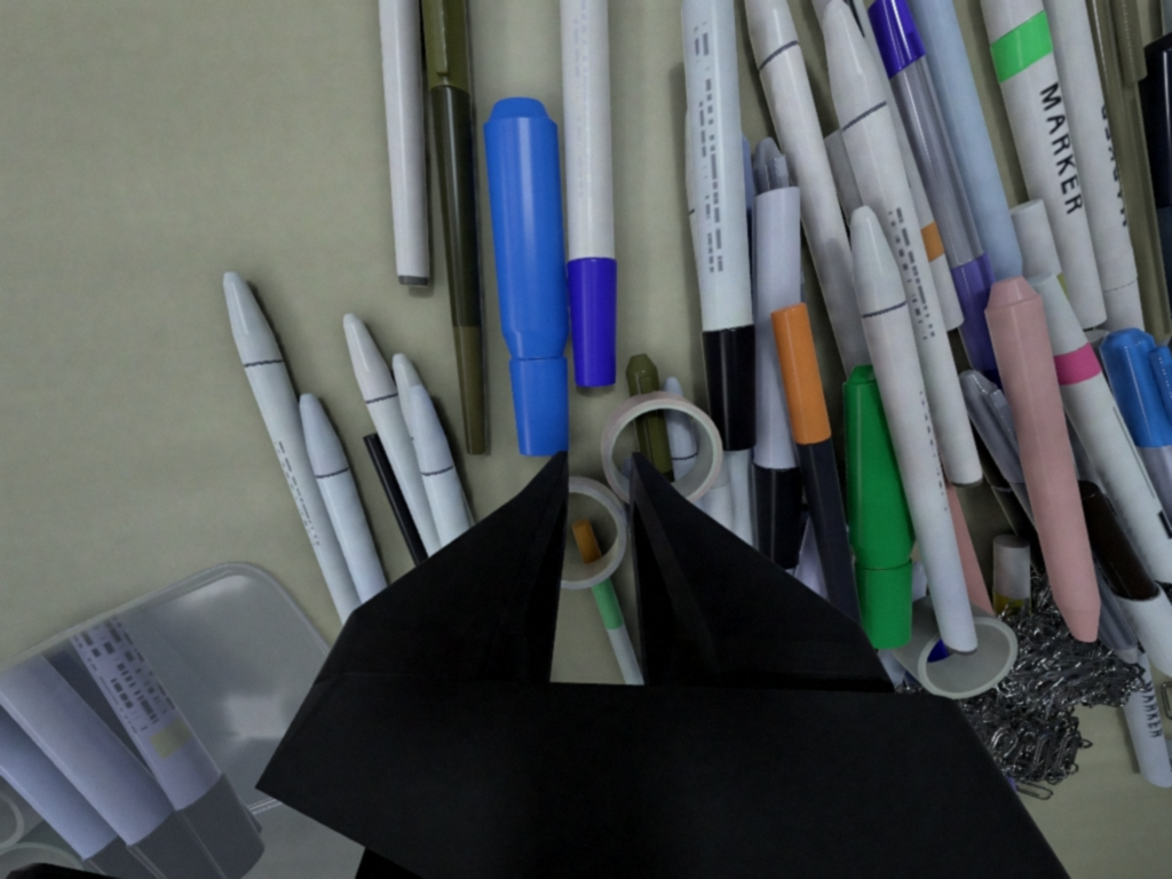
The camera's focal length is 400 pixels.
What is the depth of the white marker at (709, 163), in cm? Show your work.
Real size ≈ 1.5 cm
Edges: (691, 165), (742, 162)
Size in pixels = √((742 - 691)² + (165 - 162)²) = 51 px
Depth = focal length · real size / size in pixels = 400 · 1.5 / 51 = 11.8 cm
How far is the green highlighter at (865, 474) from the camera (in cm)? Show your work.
Real size ≈ 7.7 cm
Edges: (843, 383), (889, 568)
Size in pixels = √((889 - 843)² + (568 - 383)²) = 191 px
Depth = focal length · real size / size in pixels = 400 · 7.7 / 191 = 16.1 cm
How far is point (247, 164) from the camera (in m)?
0.138
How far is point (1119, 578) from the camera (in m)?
0.159
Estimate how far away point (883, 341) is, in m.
0.129
